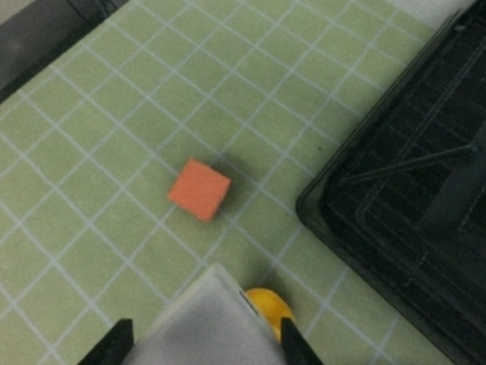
(1) For alignment with the orange cube near (194, 187), how should the TCP move across and up or down in its own frame?
Solution: 0.5 inches left and 2.1 inches up should do it.
(2) For alignment with the black dish rack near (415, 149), is a rightward move of the end effector required?
Solution: yep
(3) Is the orange cube near (194, 187) beyond where the jaws end up after a 2 inches advance along their pointing direction?
Solution: yep
(4) With 1.9 inches more along my pointing direction, would I still be short of the black dish rack?
Solution: yep
